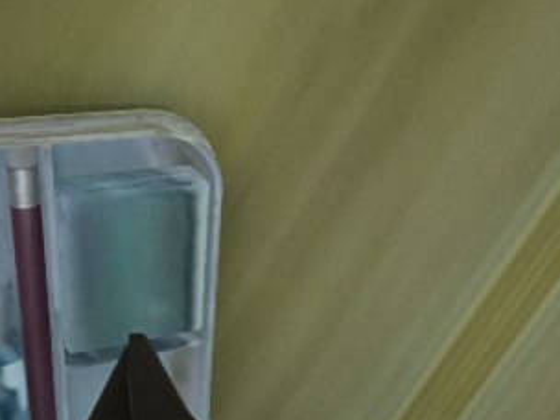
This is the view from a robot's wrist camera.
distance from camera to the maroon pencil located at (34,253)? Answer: In camera coordinates, the maroon pencil located at (34,253) has a depth of 131 mm.
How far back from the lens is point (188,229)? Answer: The camera sees point (188,229) at a depth of 142 mm.
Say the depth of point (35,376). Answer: Measured from the camera, point (35,376) is 145 mm away.
